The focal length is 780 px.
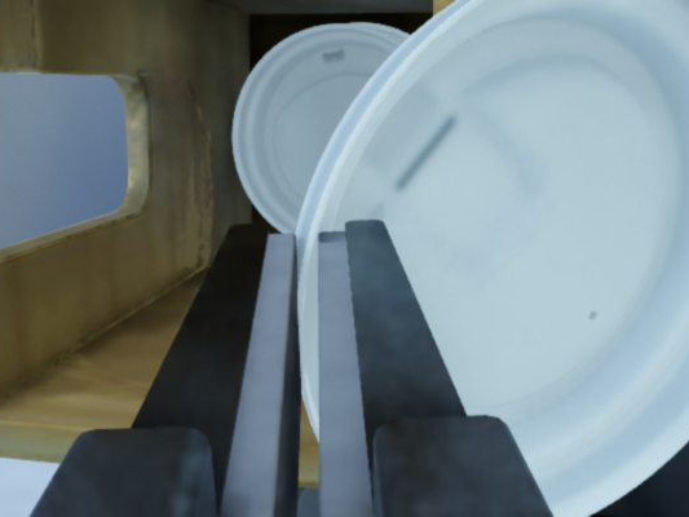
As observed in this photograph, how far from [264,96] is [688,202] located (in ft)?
0.748

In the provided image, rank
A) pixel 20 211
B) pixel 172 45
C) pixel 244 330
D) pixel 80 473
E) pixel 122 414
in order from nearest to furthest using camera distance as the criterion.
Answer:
pixel 80 473 → pixel 244 330 → pixel 122 414 → pixel 172 45 → pixel 20 211

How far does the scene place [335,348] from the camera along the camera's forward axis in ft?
0.200

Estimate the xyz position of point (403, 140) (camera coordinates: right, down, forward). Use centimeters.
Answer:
(0.8, -1.5, 10.1)

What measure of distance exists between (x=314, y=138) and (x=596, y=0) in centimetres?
23.5

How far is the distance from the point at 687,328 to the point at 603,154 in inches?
1.40

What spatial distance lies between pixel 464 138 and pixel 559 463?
56mm

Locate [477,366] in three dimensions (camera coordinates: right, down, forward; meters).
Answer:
(0.020, 0.016, 0.117)

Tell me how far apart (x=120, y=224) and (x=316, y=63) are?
12.9cm

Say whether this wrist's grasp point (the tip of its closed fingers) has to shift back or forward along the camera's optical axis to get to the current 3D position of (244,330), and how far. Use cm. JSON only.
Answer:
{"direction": "back", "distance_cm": 2.7}

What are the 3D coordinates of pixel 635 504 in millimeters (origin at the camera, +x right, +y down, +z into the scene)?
(538, 455, 1448)

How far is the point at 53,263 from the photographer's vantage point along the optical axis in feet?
0.649

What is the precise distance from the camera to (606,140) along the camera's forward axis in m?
0.113

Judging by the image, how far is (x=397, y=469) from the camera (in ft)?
0.120

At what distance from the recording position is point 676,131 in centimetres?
12.1

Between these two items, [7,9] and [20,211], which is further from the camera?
[20,211]

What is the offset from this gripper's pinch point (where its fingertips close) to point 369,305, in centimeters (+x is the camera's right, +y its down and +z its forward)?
(0.6, -0.1, -2.4)

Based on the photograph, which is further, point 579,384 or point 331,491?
point 579,384

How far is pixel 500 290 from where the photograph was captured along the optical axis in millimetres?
114

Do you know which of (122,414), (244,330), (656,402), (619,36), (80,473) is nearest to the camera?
(80,473)

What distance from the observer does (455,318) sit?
11.2 cm

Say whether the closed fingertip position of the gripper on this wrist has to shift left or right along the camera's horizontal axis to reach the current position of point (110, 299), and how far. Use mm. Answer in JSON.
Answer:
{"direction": "left", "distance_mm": 65}

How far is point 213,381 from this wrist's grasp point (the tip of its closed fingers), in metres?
0.036

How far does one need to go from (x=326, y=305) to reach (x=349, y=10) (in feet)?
0.911

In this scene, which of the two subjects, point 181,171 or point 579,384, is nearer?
point 579,384

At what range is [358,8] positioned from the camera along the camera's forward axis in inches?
12.35

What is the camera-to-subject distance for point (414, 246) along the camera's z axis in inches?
4.13
